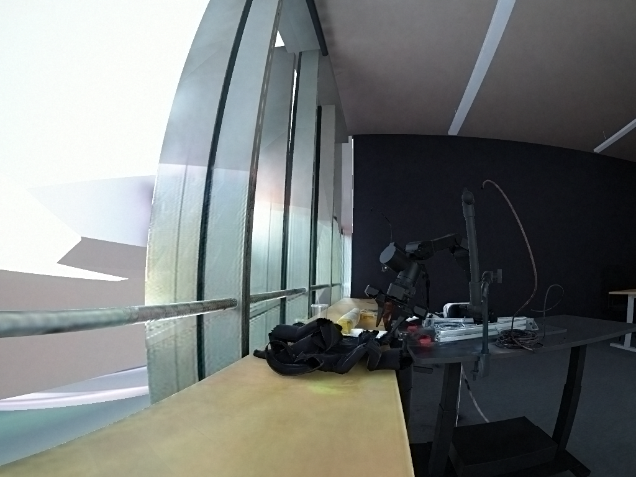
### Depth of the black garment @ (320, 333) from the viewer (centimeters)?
~81 centimetres

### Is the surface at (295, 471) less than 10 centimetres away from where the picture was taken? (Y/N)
N

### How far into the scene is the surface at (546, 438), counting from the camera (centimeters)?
~79 centimetres

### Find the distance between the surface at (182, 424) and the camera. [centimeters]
~37 centimetres

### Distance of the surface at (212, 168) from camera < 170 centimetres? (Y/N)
Y

